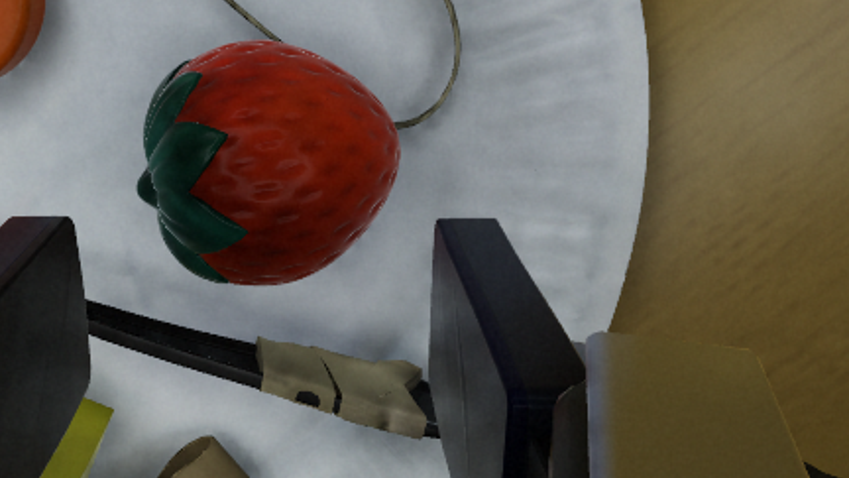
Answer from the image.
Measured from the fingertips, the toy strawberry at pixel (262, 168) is 2.9 cm away.
